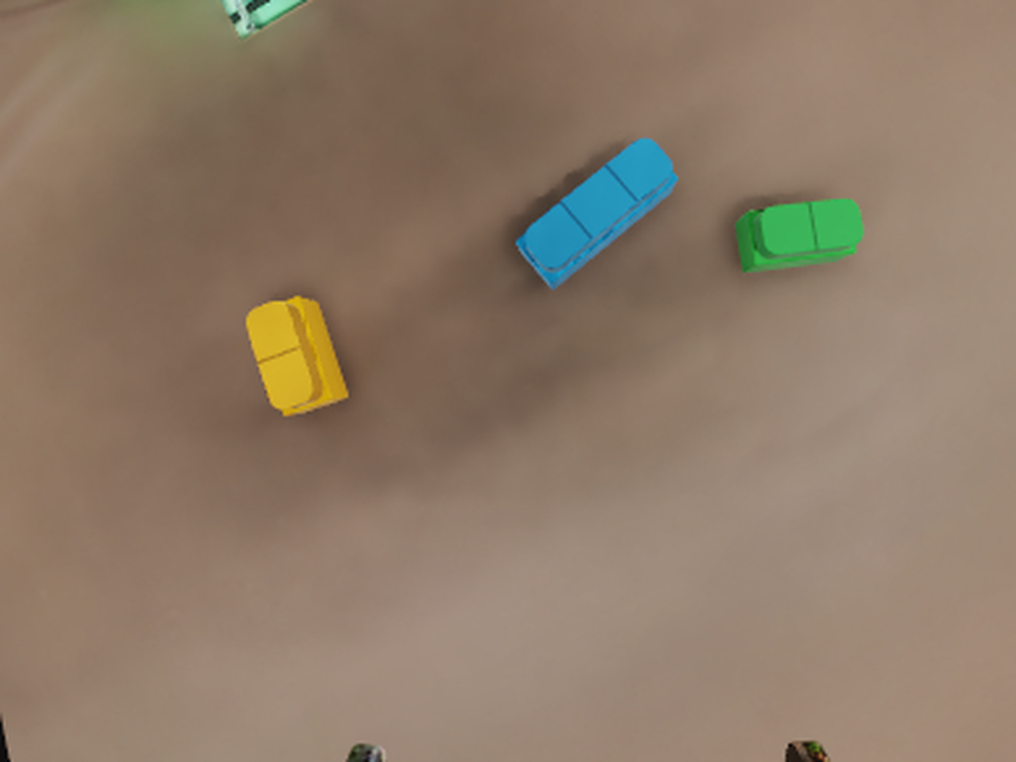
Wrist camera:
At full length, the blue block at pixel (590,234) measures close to 9.7 centimetres.
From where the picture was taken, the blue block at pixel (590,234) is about 43.4 centimetres away.
